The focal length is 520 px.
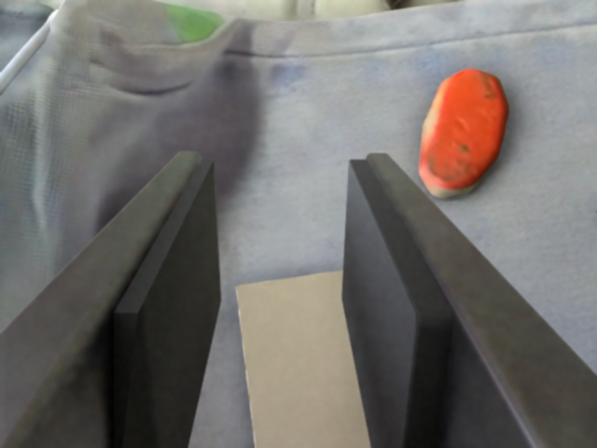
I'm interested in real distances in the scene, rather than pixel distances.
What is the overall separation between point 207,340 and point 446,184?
3.71 inches

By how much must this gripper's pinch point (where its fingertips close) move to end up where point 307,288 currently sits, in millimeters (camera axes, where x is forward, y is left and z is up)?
(46, -5, -16)

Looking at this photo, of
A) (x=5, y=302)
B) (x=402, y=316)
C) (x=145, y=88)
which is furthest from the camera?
(x=145, y=88)

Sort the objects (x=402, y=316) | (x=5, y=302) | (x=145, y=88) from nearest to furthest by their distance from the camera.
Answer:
(x=402, y=316)
(x=5, y=302)
(x=145, y=88)

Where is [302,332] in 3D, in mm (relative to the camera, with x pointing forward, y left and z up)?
(138, -1, -29)

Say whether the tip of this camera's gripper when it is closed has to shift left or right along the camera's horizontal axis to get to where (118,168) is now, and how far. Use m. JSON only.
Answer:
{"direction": "left", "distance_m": 0.048}

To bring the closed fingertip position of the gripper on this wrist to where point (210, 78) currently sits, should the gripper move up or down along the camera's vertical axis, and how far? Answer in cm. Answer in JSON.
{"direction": "up", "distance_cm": 4.7}

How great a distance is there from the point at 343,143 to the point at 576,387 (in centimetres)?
13.5

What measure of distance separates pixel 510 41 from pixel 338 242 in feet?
0.28

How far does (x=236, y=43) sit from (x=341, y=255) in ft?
0.26

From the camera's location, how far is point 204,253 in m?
0.08

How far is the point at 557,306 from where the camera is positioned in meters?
0.14

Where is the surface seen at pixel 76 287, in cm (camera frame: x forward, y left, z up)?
(4.5, 1.9, -0.5)

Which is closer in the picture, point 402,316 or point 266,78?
point 402,316

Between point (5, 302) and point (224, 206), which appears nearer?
point (5, 302)

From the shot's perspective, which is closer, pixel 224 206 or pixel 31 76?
pixel 31 76

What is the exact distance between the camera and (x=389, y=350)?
0.06 m

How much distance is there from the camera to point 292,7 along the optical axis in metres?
0.18

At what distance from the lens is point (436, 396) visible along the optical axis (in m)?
0.05

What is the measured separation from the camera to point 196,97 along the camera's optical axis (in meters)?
0.16

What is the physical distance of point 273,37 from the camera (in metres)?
0.18

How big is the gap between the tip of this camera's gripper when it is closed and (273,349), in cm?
5.2

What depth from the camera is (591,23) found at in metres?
0.17

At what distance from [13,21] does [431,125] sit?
0.15 metres

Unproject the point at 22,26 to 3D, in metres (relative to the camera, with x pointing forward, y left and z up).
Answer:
(0.181, 0.096, 0.069)

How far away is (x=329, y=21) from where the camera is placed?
17.8 centimetres

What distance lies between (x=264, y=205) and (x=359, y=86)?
0.167 feet
